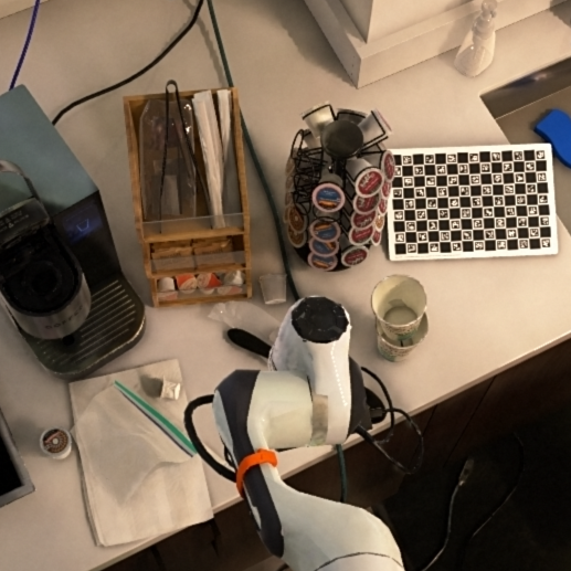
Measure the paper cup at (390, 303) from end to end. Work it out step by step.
Real size ≈ 8.7 cm
Edge pixels: (371, 295), (421, 316)
Size in the image = sqrt((421 - 371)^2 + (316 - 295)^2) = 54 px
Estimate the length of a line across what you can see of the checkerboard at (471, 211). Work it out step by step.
Real size ≈ 19.7 cm
Edge pixels: (469, 146), (473, 257)
Size in the image = sqrt((473 - 469)^2 + (257 - 146)^2) = 111 px
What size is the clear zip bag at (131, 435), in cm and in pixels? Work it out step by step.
Real size ≈ 14.1 cm
Edge pixels: (90, 468), (159, 414)
Size in the image = sqrt((159 - 90)^2 + (468 - 414)^2) = 88 px
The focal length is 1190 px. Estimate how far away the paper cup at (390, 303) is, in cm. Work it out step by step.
Depth = focal length * real size / size in the image = 1190 * 8.7 / 54 = 191.7 cm
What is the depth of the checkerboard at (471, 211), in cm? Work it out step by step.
Depth = focal length * real size / size in the image = 1190 * 19.7 / 111 = 211.2 cm
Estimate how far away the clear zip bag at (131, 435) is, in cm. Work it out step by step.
Depth = focal length * real size / size in the image = 1190 * 14.1 / 88 = 190.7 cm
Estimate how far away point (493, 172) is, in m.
2.115
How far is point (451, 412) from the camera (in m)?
2.227
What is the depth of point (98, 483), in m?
1.923
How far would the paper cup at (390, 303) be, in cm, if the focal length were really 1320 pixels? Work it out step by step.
Depth = focal length * real size / size in the image = 1320 * 8.7 / 54 = 212.7 cm
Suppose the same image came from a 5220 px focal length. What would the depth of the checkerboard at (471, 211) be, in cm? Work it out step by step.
Depth = focal length * real size / size in the image = 5220 * 19.7 / 111 = 926.4 cm
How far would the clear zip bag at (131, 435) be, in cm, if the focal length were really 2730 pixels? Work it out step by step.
Depth = focal length * real size / size in the image = 2730 * 14.1 / 88 = 437.4 cm
